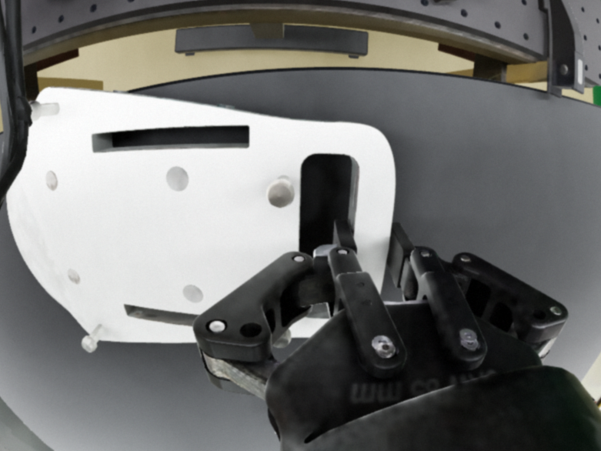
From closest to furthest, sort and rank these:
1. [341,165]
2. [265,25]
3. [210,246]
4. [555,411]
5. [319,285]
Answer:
[555,411], [319,285], [210,246], [341,165], [265,25]

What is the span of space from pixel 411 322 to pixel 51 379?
1.483 feet

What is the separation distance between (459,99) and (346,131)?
97 mm

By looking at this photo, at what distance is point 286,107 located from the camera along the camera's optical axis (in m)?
0.159

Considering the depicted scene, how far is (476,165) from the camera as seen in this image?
17.8 cm

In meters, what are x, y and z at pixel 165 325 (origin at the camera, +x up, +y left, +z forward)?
(-0.068, 0.092, 0.176)

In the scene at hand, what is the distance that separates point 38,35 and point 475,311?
1.040ft

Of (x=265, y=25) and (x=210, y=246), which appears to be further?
(x=265, y=25)

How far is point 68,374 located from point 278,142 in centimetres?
37.5

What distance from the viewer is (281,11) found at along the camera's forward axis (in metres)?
0.144

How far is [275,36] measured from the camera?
2.211 feet

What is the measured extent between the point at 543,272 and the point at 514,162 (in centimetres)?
13.9

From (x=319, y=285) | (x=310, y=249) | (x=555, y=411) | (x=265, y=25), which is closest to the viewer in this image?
(x=555, y=411)

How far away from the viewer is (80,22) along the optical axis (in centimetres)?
11.8

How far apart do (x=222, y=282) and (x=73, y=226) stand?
0.109 meters

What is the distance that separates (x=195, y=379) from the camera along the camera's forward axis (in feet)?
0.801

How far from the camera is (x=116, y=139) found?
0.520 ft

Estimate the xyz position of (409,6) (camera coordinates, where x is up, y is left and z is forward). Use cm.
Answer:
(13.0, -6.4, 13.1)

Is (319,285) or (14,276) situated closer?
(319,285)

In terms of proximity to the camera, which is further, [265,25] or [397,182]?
[265,25]

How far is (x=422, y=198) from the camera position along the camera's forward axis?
186 millimetres

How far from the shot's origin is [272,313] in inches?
4.03

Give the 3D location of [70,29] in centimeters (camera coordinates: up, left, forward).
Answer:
(12.7, 15.8, 12.1)
